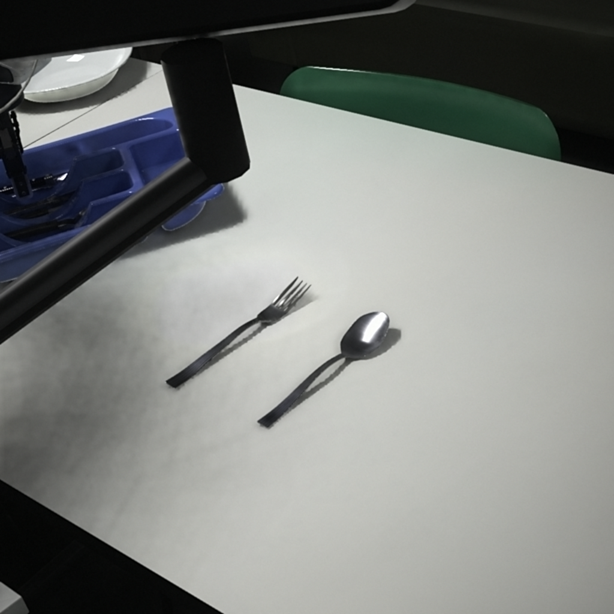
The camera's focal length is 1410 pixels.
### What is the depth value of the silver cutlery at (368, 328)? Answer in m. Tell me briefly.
1.44 meters, roughly.

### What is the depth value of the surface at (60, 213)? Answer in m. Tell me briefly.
1.79 meters, roughly.

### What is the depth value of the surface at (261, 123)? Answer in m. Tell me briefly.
1.93 meters, roughly.

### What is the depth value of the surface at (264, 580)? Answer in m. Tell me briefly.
1.18 meters, roughly.

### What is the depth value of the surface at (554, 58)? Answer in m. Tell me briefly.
2.89 meters, roughly.

